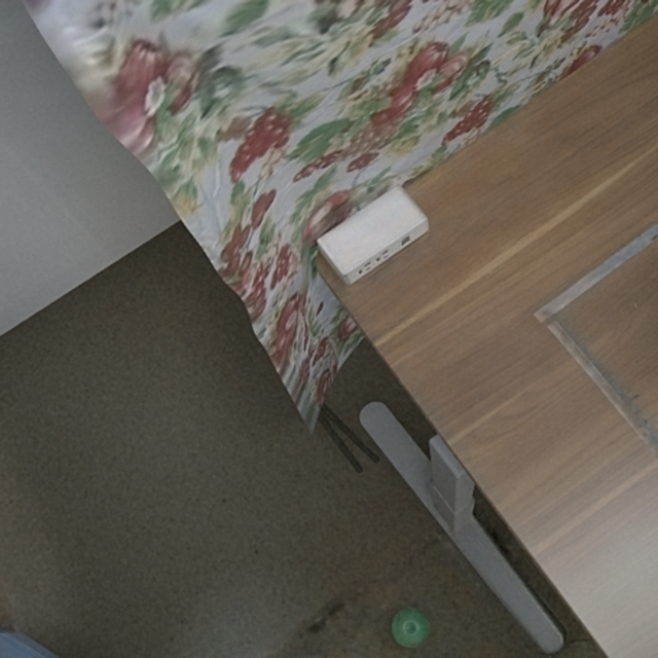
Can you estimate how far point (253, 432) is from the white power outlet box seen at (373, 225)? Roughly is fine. About 3 ft.
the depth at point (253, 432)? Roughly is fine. About 7 ft.
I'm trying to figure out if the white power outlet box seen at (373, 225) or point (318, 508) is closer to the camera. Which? The white power outlet box seen at (373, 225).
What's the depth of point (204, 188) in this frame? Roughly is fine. About 3 ft.
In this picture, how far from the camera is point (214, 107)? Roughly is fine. About 3 ft.
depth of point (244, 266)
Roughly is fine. About 3 ft.
